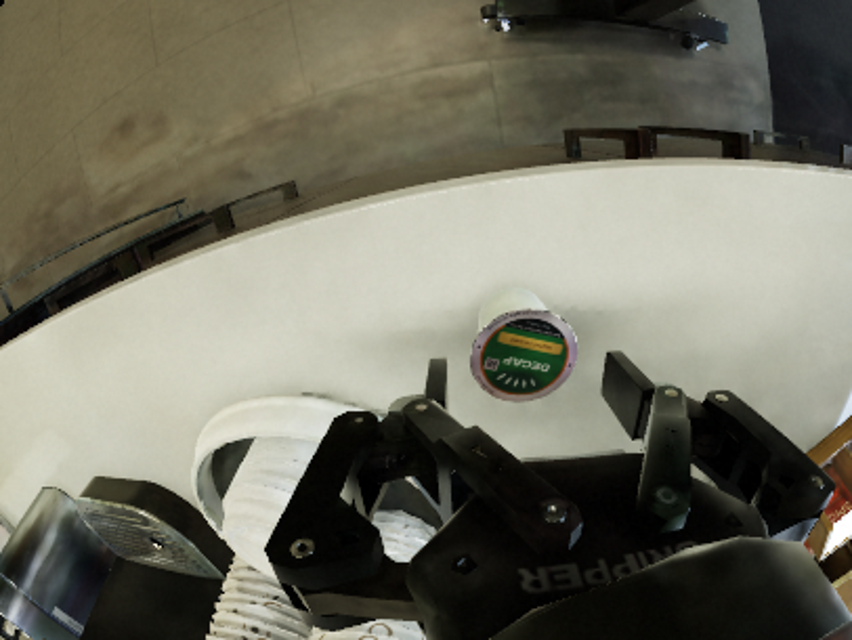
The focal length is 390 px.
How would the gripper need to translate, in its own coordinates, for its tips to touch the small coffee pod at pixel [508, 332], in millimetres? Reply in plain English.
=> Should be 6 millimeters to the left, 13 millimeters up and 9 millimeters forward.
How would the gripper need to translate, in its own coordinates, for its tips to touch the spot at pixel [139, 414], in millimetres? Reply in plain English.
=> Should be 295 millimeters to the left, 75 millimeters down and 67 millimeters forward.
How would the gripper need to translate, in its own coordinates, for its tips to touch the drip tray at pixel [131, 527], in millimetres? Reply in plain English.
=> Should be 367 millimeters to the left, 206 millimeters down and 43 millimeters forward.
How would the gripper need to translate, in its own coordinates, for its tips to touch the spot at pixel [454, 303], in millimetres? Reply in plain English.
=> Should be 29 millimeters to the left, 14 millimeters up and 54 millimeters forward.
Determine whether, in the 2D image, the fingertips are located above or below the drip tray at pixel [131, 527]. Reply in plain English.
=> The fingertips appear above the drip tray at pixel [131, 527] in the 2D image.
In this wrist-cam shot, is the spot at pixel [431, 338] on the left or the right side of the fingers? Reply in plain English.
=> Pretty sure it's left.
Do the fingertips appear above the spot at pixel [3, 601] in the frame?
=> Yes.
